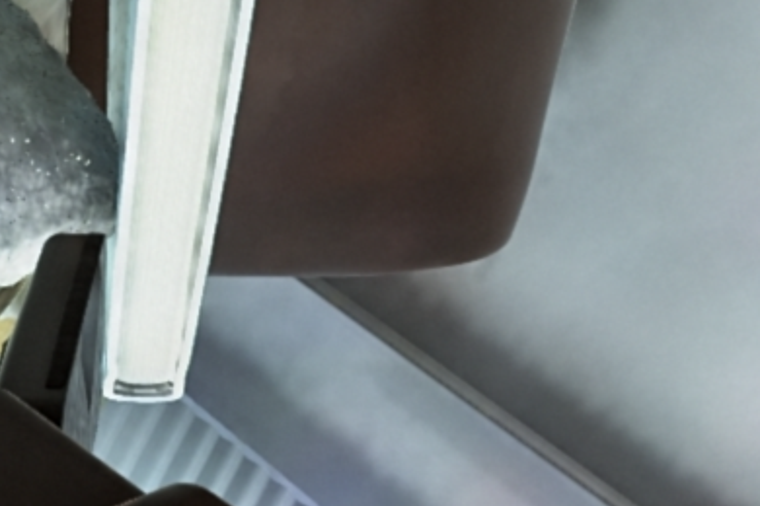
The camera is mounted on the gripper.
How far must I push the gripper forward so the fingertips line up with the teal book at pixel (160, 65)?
4.3 inches.
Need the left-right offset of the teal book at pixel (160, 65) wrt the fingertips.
1.8 inches left.
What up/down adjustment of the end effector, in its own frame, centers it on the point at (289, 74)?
4.1 inches down.
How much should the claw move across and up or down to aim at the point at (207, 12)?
1.4 inches left, 0.2 inches up.
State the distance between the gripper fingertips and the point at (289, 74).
17.0 inches.
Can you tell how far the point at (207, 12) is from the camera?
10.5 inches.
